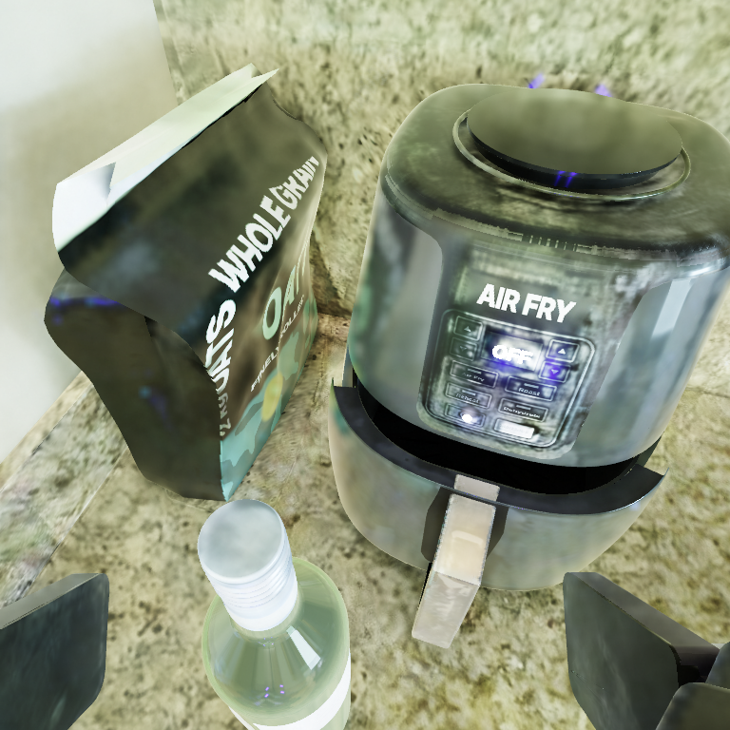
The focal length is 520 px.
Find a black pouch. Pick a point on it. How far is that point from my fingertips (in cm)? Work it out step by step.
Where the fingertips would meet: pixel (338, 610), depth ≈ 11.0 cm
Black pouch: pixel (183, 362), depth ≈ 40.4 cm
Forward = object depth - fingertip depth = 40.4 - 11.0 = 29.4 cm
Right of the fingertips ≈ -13.5 cm
Down from the fingertips ≈ -5.4 cm
Total distance = sqrt(forward^2 + right^2 + down^2) = sqrt(29.4^2 + (-13.5)^2 + (-5.4)^2) = 32.8 cm
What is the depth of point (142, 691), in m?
0.410
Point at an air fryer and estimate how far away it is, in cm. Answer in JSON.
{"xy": [504, 211], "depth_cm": 28.2}
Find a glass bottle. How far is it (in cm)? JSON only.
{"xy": [282, 650], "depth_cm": 22.6}
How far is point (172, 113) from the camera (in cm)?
36.7
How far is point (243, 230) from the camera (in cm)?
38.5
